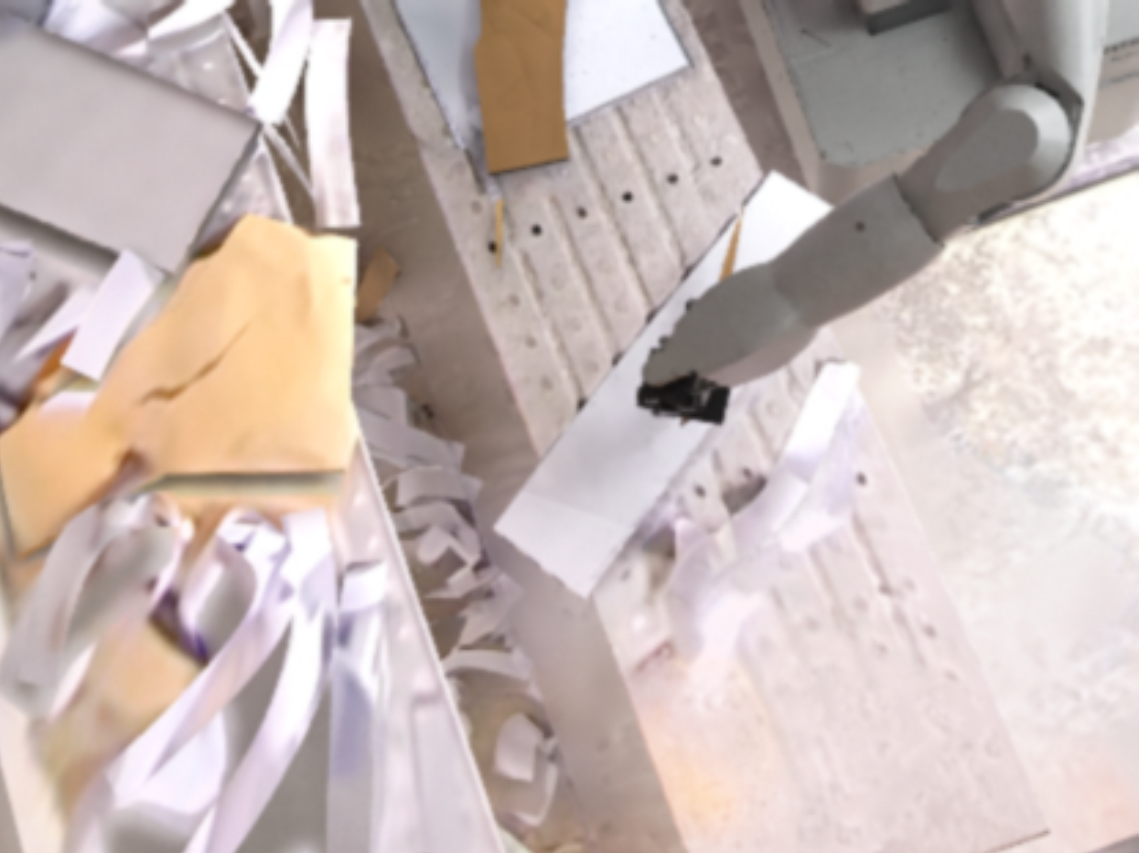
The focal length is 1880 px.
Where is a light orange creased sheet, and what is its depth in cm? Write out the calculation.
Pixel: (251, 412)
Edges: (30, 412), (353, 327)
Size in pixels = sqrt((353 - 30)^2 + (412 - 327)^2) = 334 px
Physical size ≈ 36.1 cm
Distance from the camera = focal length * physical size / size in pixels = 1880 * 36.1 / 334 = 203.2 cm
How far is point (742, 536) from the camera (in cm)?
226.5
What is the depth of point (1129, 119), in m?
2.737
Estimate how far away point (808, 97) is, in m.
2.686
